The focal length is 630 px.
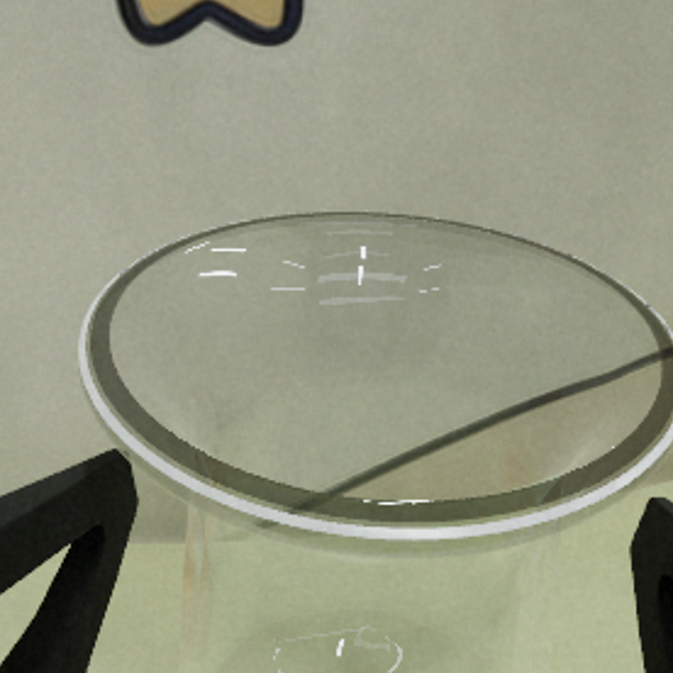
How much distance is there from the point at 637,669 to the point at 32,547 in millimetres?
229

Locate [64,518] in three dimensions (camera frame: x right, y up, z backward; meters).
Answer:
(-0.042, -0.029, -0.088)

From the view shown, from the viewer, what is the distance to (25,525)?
7.8 cm

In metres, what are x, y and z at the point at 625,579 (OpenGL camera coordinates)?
(0.126, -0.114, -0.249)

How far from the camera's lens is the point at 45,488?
0.09 meters

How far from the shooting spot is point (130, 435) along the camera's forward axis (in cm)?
6.5

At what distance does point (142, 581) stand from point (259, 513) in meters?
0.22

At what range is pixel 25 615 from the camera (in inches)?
8.79

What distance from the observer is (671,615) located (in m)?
0.09

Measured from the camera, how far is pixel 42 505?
0.08 metres

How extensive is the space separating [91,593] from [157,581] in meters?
0.17

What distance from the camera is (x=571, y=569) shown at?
257 mm

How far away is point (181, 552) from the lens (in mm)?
265

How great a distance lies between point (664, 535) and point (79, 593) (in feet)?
0.32

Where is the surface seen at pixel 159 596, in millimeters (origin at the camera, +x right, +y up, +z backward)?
(-75, -109, -242)

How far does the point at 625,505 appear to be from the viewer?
29.0cm

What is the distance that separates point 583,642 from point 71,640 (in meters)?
0.21
